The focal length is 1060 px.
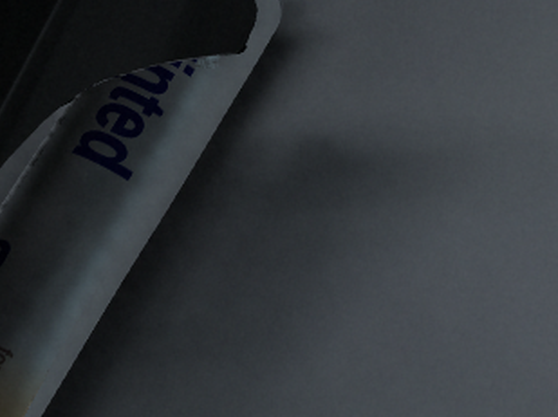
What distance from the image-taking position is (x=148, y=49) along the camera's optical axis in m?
0.192

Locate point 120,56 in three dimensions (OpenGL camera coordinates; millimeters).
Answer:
(-27, 25, -180)

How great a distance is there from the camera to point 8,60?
144 mm

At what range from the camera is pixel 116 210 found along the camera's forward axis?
0.241 meters

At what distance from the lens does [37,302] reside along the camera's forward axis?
0.226m

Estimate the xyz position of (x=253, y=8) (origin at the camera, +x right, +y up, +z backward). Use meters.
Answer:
(-0.006, 0.044, -0.234)

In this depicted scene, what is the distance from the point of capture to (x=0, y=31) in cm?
14.2

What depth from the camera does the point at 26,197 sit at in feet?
0.787

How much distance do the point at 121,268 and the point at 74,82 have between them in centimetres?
8.4

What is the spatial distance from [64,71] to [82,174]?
8.4 centimetres

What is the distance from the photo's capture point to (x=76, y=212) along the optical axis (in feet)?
0.778

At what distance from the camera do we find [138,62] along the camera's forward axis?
0.189m

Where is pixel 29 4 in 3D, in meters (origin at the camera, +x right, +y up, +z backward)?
(-0.033, 0.028, -0.146)

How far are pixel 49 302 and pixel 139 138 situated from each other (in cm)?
4.6

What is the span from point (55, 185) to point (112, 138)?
0.70 inches

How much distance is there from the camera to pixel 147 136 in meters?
0.251

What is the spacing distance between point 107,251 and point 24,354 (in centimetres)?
3.0
